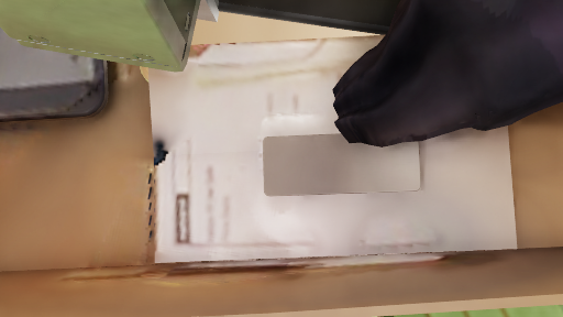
What's the camera depth reading for the small grey rectangle at (285, 167)? Use inches. Digits only. Answer: 17.5
Find the distance between the spot at pixel (108, 157) and the camera. Use inches. Digits only. Answer: 18.0
Quick one: depth of the spot at pixel (411, 295)? Use inches. Digits only. Answer: 15.2
